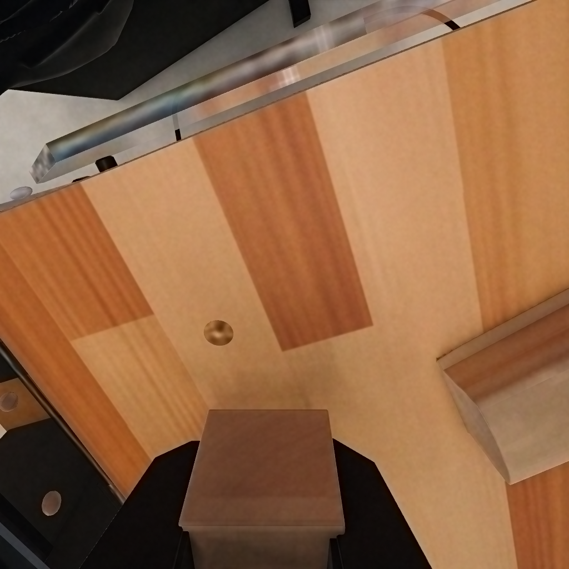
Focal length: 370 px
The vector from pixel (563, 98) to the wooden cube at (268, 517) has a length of 4.3 inches.
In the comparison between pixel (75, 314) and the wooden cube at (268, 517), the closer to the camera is the wooden cube at (268, 517).
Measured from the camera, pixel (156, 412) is 4.9 inches away.
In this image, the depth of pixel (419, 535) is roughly 5.9 inches.
